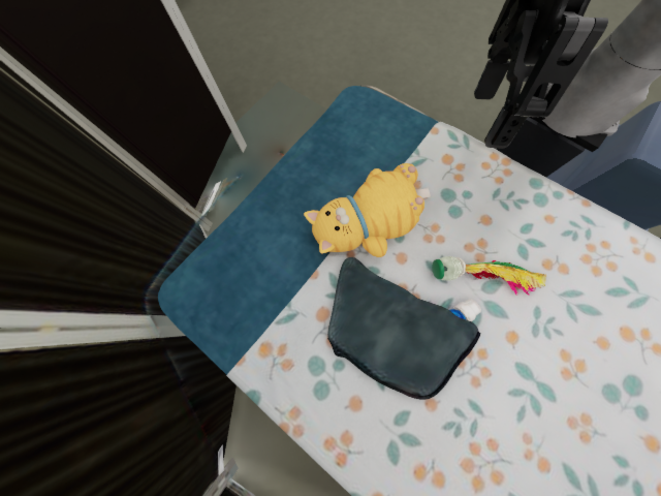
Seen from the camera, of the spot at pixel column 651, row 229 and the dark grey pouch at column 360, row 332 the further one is the spot at pixel column 651, row 229.
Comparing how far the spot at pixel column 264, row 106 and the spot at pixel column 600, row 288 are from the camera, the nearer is the spot at pixel column 600, row 288.
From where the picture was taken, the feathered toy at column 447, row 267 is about 44.5 cm away.
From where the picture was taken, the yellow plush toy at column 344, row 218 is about 41.2 cm away.
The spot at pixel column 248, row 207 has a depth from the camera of 52.2 cm.
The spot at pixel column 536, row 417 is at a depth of 39.8 cm.
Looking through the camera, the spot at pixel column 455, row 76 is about 155.6 cm away.
